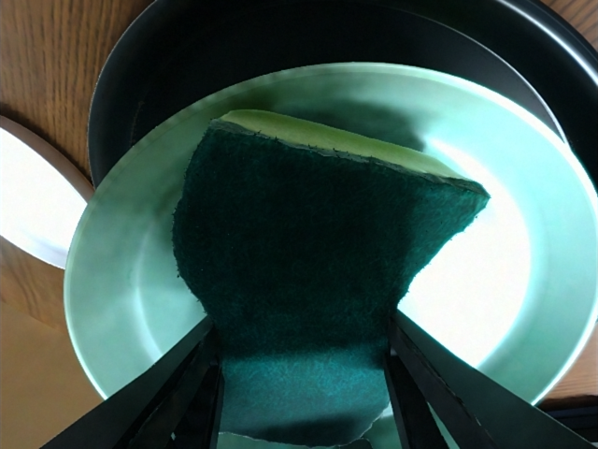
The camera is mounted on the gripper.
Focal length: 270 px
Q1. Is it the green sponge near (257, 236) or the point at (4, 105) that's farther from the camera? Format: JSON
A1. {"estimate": "point at (4, 105)"}

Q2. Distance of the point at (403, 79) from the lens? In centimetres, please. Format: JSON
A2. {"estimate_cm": 6.3}

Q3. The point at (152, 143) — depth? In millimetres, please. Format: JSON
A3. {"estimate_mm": 67}

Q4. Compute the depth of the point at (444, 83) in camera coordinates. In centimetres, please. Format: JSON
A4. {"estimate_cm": 6.2}

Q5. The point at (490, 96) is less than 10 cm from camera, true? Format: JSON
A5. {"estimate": true}

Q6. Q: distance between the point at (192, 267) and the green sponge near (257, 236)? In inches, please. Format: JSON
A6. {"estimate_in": 0.8}

